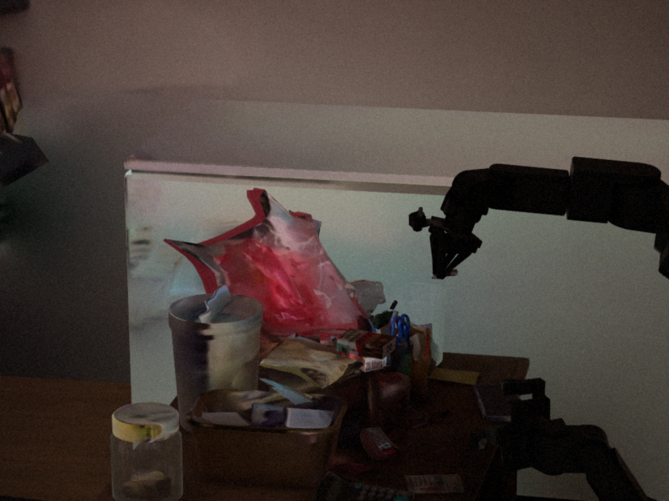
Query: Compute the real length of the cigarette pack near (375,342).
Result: 0.10 meters
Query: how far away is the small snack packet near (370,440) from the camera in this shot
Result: 3.72 meters
